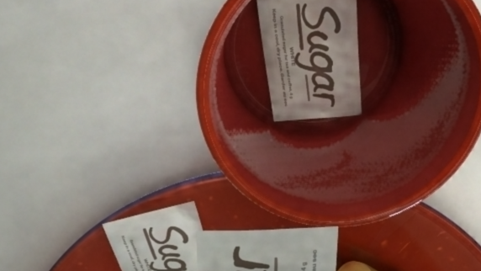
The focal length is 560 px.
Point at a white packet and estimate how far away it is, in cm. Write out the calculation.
Position in the image: (289, 32)
Edges: (263, 50), (358, 42)
Size in pixels = sqrt((358 - 263)**2 + (50 - 42)**2) = 95 px
Actual size ~ 4.0 cm
Depth = focal length * actual size / size in pixels = 560 * 4.0 / 95 = 23.6 cm
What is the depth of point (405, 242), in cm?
25.7
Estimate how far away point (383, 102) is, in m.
0.247
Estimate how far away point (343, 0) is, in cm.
23.4
